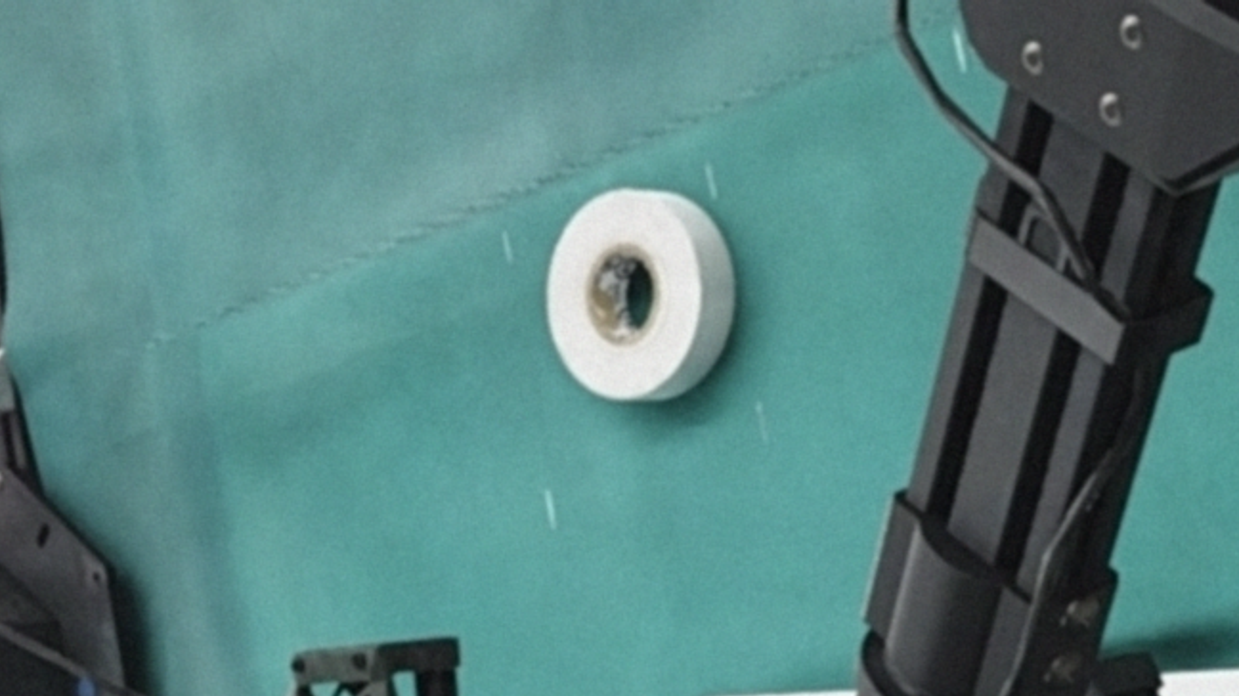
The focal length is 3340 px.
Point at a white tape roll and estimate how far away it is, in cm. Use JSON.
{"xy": [631, 218], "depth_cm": 122.5}
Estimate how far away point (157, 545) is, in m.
1.452
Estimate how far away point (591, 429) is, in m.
1.272
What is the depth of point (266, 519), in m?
1.397
